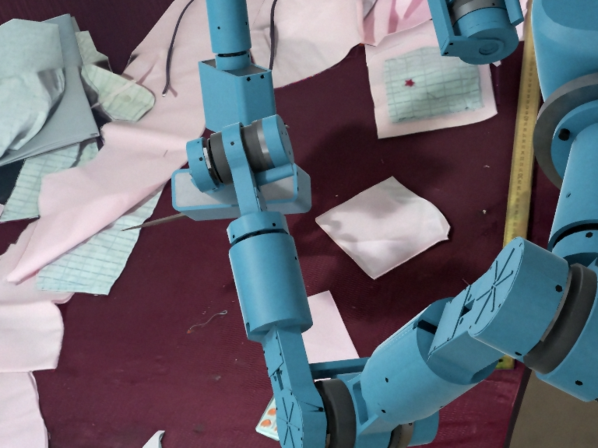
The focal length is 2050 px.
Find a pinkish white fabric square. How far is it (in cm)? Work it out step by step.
Pixel: (392, 230)
Edge pixels: (343, 249), (429, 201)
Apparent size = √((429 - 343)² + (249 - 201)²) = 98 px
Real size ≈ 12.5 cm
Distance from the camera = focal length × real size / apparent size = 2050 × 12.5 / 98 = 261.5 cm
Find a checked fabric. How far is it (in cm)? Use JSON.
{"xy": [23, 190], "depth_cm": 269.0}
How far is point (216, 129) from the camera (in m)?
2.489
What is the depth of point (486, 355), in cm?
176.3
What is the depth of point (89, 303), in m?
2.537
